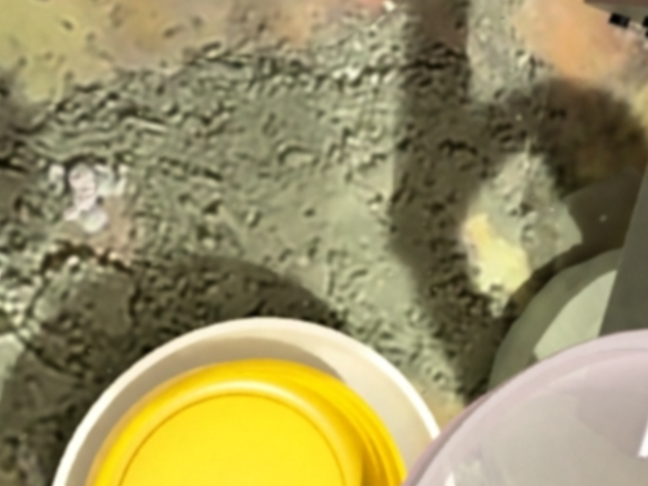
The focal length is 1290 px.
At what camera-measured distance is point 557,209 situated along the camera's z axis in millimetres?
297

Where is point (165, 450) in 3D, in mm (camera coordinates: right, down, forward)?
(-31, 41, 257)

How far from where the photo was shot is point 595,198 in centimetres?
30.0

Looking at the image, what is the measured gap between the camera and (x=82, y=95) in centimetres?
26.2

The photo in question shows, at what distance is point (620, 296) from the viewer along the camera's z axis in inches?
9.32

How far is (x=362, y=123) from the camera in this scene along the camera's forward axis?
0.279m

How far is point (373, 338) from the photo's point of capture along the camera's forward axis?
0.280 metres

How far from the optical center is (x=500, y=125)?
291 mm

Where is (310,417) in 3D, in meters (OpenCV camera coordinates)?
(-0.003, 0.036, 0.268)

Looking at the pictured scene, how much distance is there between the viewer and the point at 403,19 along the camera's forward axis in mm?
283

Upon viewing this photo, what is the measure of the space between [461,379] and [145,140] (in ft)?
0.287

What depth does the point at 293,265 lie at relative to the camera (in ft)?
0.895

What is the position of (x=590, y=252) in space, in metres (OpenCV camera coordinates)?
(0.062, 0.002, 0.298)
